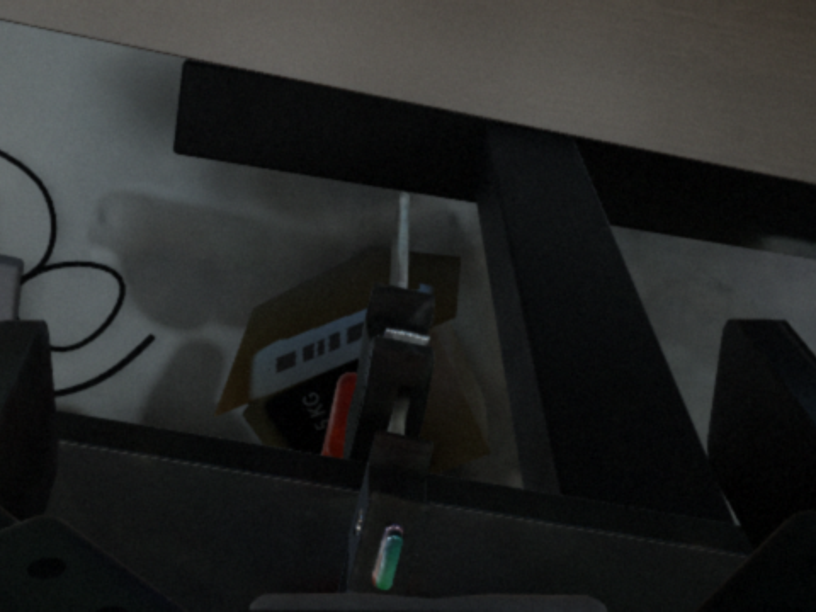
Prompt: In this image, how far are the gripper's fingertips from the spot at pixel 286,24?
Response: 24 centimeters

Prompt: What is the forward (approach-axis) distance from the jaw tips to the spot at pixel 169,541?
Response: 18 centimeters

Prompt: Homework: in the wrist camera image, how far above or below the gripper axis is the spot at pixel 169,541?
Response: 15 centimeters down

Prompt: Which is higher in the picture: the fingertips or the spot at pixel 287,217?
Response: the spot at pixel 287,217

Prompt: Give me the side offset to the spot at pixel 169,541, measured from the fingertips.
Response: 5 centimeters left

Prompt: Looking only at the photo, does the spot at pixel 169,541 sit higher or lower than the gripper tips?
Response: lower

